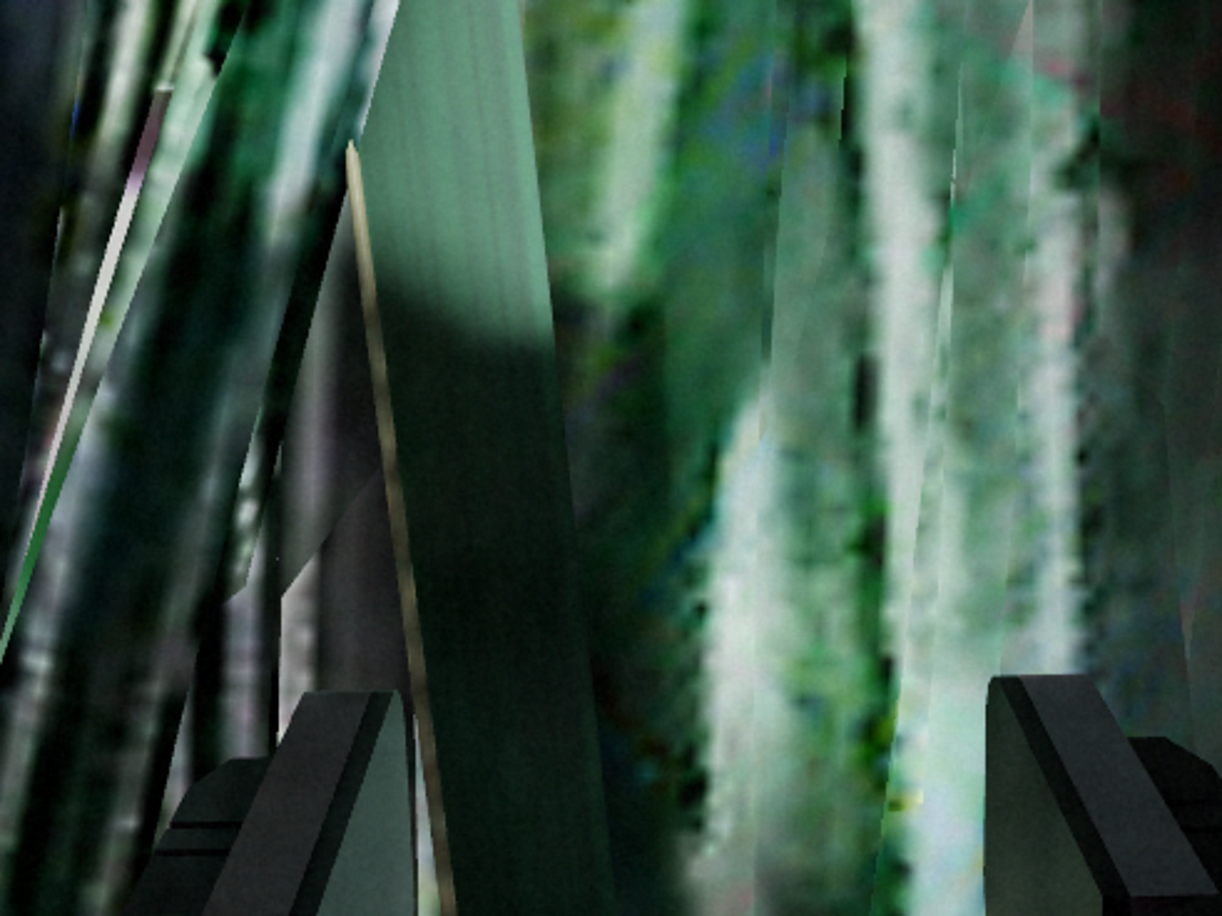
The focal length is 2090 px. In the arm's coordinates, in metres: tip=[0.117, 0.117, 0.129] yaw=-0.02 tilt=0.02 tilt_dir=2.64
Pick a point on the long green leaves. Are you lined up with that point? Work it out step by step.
Long green leaves: pixel (446, 100)
Where the gripper would land: (693, 461)
Offset right in the picture ≈ -0.026 m
Offset up in the picture ≈ 0.044 m
Picture right, in the arm's axes = (cos(yaw), sin(yaw)) = (cos(-0.02), sin(-0.02)) = (1.000, -0.020)
Picture up, in the arm's axes = (-sin(yaw), cos(yaw)) = (0.020, 1.000)
Move = offset right × picture right + offset up × picture up = -0.026 × (1.000, -0.020) + 0.044 × (0.020, 1.000) = (-0.025, 0.045) m
New position = tip + move = (0.117, 0.117) + (-0.025, 0.045) = (0.092, 0.162) m
Distance to move = √((-0.025)² + 0.045²) = 0.051 m
Lined up (within 0.02 m)? 0.051 ≥ 0.02, so no
